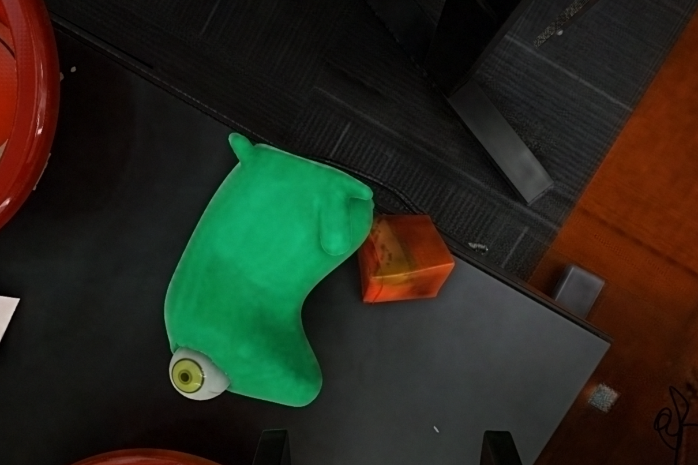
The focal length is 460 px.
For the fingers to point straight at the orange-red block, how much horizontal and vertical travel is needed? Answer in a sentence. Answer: For a straight-on approach to the orange-red block, shift the end effector 1.2 cm to the right and 1.1 cm up.
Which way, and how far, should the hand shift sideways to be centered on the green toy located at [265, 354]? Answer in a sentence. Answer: The TCP must translate sideways to align with the green toy located at [265, 354], by 4.7 cm to the left.
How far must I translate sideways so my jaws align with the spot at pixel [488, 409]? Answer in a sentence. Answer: Taken left-right from the claw, the spot at pixel [488, 409] is located 6.5 cm to the right.
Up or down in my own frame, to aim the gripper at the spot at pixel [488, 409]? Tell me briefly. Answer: It's down in the gripper's frame.
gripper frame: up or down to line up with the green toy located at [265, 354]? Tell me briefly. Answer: It's down in the gripper's frame.
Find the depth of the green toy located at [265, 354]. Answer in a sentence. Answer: The green toy located at [265, 354] lies at roughly 19.6 cm from the camera.
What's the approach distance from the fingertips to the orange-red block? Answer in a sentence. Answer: The gripper's remaining advance to be level with the orange-red block is 8.4 cm.
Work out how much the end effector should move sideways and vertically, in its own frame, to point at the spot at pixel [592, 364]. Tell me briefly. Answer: Move 12.2 cm to the right and 5.7 cm down.
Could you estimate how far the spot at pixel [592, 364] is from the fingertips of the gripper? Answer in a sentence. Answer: The distance separating the spot at pixel [592, 364] from the fingertips is 17.0 cm.
